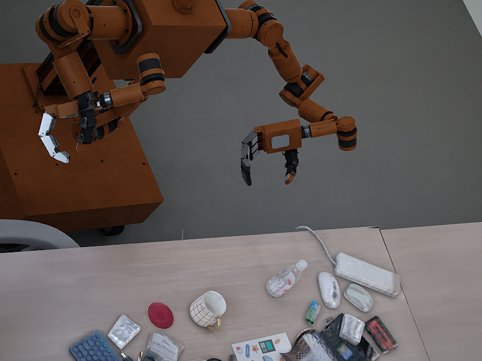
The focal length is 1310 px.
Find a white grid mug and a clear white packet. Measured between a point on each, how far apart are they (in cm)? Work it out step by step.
White grid mug: at (214, 305), depth ≈ 399.9 cm
Clear white packet: at (171, 351), depth ≈ 382.1 cm
Difference in the image plane ≈ 16.6 cm
Depth difference = 399.9 - 382.1 = 17.8 cm
Distance = sqrt(difference in the image plane^2 + depth difference^2) = sqrt(16.6^2 + 17.8^2) = 24.3 cm
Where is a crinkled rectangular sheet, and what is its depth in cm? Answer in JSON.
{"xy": [305, 350], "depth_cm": 413.5}
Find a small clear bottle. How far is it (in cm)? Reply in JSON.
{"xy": [292, 272], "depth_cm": 410.5}
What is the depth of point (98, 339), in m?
3.702
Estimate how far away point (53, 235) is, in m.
3.871
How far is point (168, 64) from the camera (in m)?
4.272
